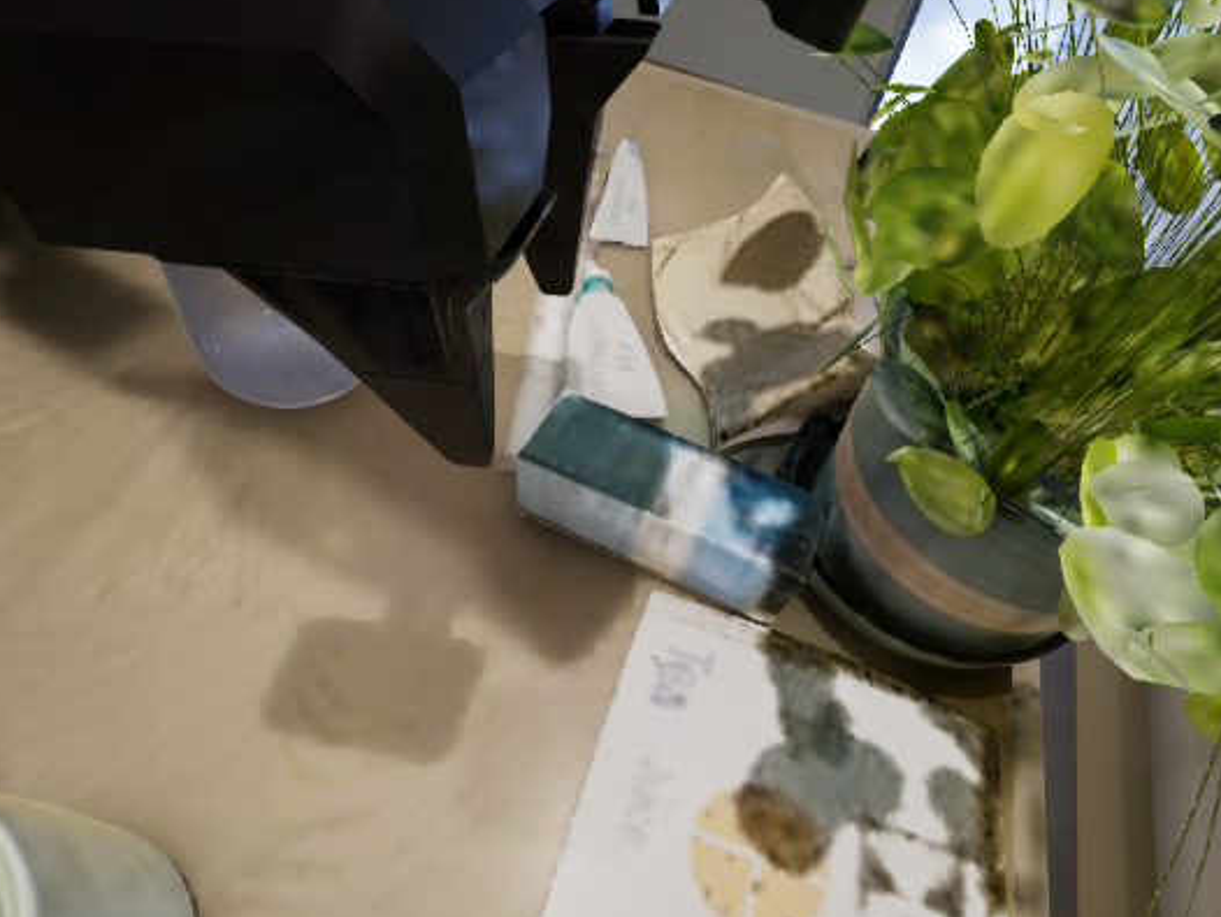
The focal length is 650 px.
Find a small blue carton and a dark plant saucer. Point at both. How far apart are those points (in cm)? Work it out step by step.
Small blue carton: at (741, 525), depth ≈ 25.4 cm
Dark plant saucer: at (846, 604), depth ≈ 27.0 cm
Gap in the image plane ≈ 5.6 cm
Depth gap = 27.0 - 25.4 = 1.6 cm
Straight-line distance = √(gap in the image plane² + depth gap²) = √(5.6² + 1.6²) = 5.8 cm
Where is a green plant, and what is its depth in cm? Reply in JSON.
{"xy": [978, 491], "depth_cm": 17.9}
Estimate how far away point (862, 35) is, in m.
0.220
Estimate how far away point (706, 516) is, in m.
0.254
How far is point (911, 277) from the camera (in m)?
0.179
